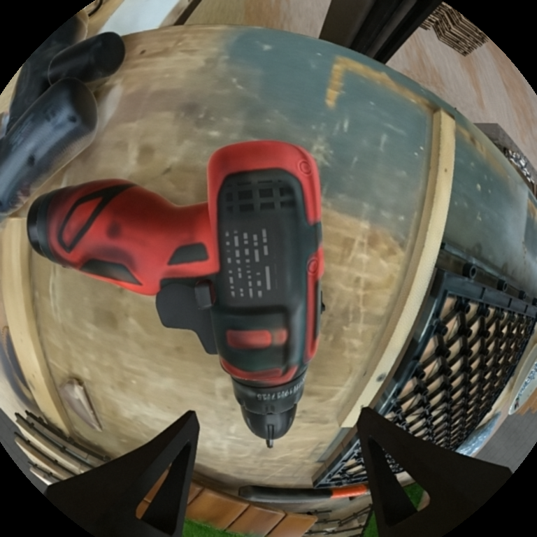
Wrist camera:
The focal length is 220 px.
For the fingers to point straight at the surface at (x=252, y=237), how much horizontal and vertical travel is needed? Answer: 0.012 metres to the left and 0.082 metres up
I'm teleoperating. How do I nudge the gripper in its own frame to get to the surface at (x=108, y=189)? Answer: 0.091 metres to the left, 0.110 metres up and 0.031 metres forward
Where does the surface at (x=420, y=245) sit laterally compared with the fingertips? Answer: 0.107 metres to the right
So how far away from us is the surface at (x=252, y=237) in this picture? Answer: About 0.091 metres
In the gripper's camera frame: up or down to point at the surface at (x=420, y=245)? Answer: Up
